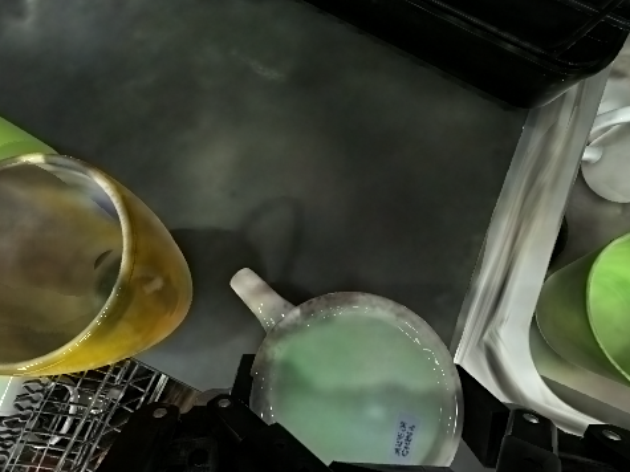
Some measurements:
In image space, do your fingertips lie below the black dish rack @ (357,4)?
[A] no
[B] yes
[B]
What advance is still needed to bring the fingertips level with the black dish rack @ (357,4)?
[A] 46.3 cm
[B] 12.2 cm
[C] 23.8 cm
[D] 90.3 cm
[B]
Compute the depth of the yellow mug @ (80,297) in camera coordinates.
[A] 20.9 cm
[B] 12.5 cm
[A]
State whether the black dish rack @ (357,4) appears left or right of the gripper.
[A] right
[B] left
[A]
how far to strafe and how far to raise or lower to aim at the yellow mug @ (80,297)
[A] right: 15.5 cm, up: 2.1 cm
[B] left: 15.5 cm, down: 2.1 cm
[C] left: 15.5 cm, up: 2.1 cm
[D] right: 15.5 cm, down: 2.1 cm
[C]
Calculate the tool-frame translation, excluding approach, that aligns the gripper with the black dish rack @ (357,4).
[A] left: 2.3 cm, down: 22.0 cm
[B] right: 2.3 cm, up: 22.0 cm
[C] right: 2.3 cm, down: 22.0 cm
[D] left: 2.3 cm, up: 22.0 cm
[B]
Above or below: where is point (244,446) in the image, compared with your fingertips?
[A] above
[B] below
[B]
